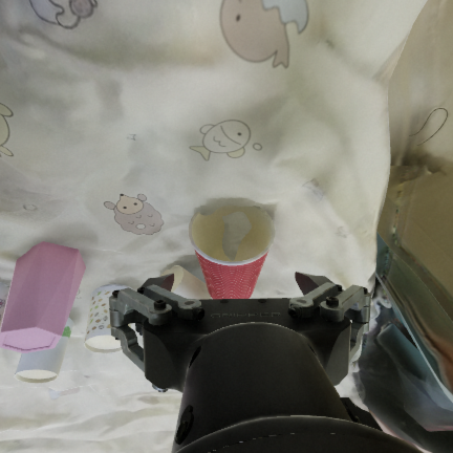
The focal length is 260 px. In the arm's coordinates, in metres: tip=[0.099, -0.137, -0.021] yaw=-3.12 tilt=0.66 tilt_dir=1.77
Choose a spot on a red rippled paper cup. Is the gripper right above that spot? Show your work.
Red rippled paper cup: at (256, 245)
Where the gripper would land: (232, 264)
Gap right in the image ≈ 0.042 m
Gap up in the image ≈ -0.049 m (measured parallel to the ground, though from here the point appears above the landing spot)
Image right, in the arm's axes = (cos(yaw), sin(yaw)) = (cos(-3.12), sin(-3.12)) = (-1.000, -0.022)
Image up, in the arm's axes = (-sin(yaw), cos(yaw)) = (0.022, -1.000)
Move = gap right × image right + gap up × image up = 0.042 × (-1.000, -0.022) + (-0.049) × (0.022, -1.000) = (-0.043, 0.048) m
New position = tip + move = (0.099, -0.137) + (-0.043, 0.048) = (0.056, -0.089) m
Distance to move = √((-0.043)² + 0.048²) = 0.064 m
Lined up (within 0.02 m)? 0.064 ≥ 0.02, so no
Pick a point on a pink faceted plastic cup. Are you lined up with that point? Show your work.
Pink faceted plastic cup: at (38, 294)
Where the gripper would land: (232, 264)
Gap right in the image ≈ -0.188 m
Gap up in the image ≈ -0.032 m
Image right, in the arm's axes = (cos(yaw), sin(yaw)) = (cos(-3.12), sin(-3.12)) = (-1.000, -0.022)
Image up, in the arm's axes = (-sin(yaw), cos(yaw)) = (0.022, -1.000)
Move = gap right × image right + gap up × image up = -0.188 × (-1.000, -0.022) + (-0.032) × (0.022, -1.000) = (0.187, 0.036) m
New position = tip + move = (0.099, -0.137) + (0.187, 0.036) = (0.286, -0.101) m
Distance to move = √(0.187² + 0.036²) = 0.190 m
Lined up (within 0.02 m)? 0.190 ≥ 0.02, so no
